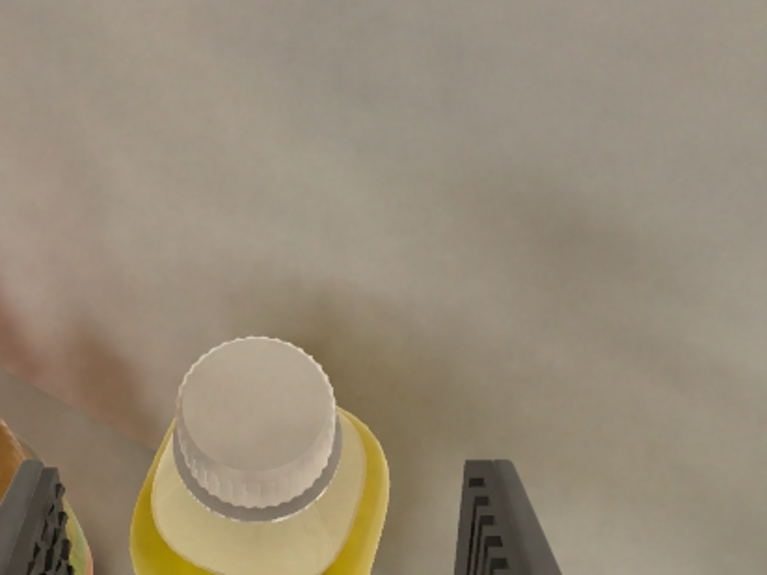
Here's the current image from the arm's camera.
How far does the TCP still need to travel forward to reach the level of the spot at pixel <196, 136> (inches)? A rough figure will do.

3 inches.

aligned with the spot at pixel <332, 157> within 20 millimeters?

No.

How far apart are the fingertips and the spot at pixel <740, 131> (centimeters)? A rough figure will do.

About 9 centimeters.

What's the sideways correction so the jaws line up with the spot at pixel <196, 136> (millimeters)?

Around 17 millimeters left.

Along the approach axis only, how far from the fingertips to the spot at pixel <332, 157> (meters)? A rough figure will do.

0.06 meters in the pointing direction.

